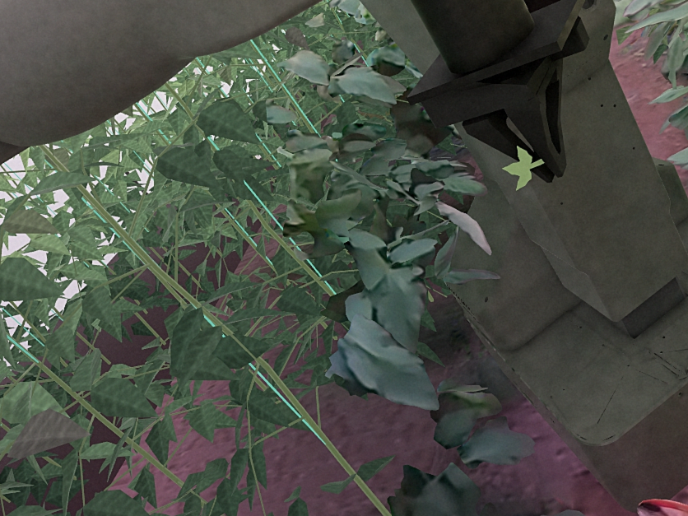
Query: Which of pixel [665, 471] or pixel [425, 95] is the shorter distance from the camera?
Result: pixel [425, 95]
Query: So how far away from us is pixel [538, 90] in this picture?
Result: 32.3 cm
Query: What's the camera's distance to pixel [609, 161]?
Result: 81.6 cm
